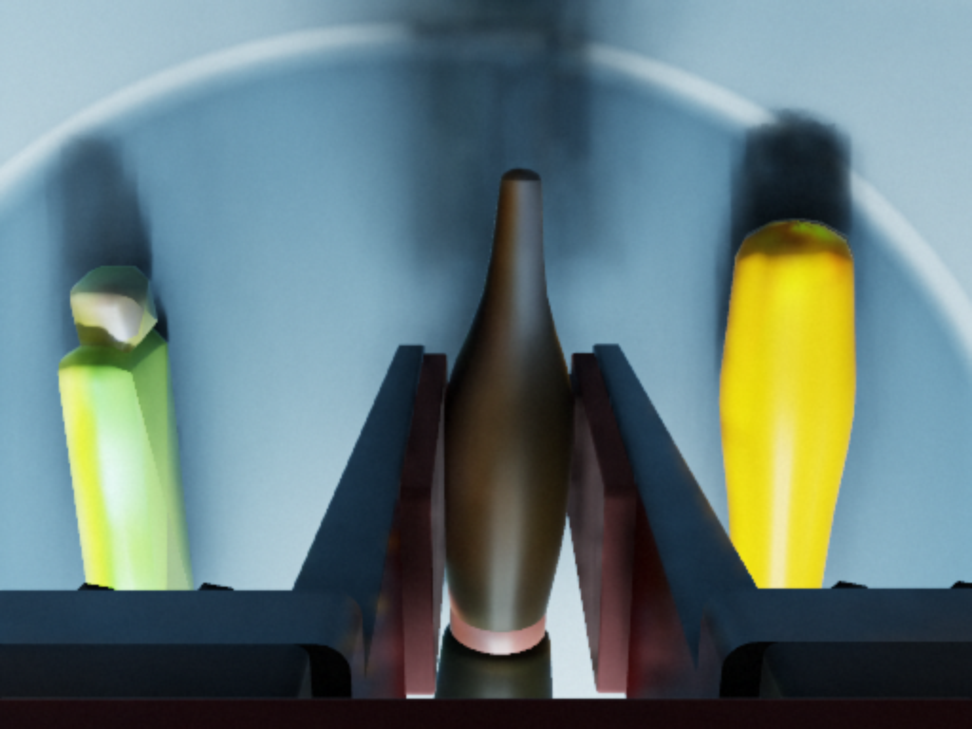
**The gripper should point straight at the yellow handled screwdriver located at [771, 365]. How far must it move in each in-plane direction? (in cm) Format: JSON Use signs: + is right and down.**
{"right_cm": 3.7, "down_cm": -0.7}

**Compute the distance along the gripper's forward axis from the finger tips to the yellow handled screwdriver located at [771, 365]. (in cm) Format: JSON**
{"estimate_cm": 0.7}

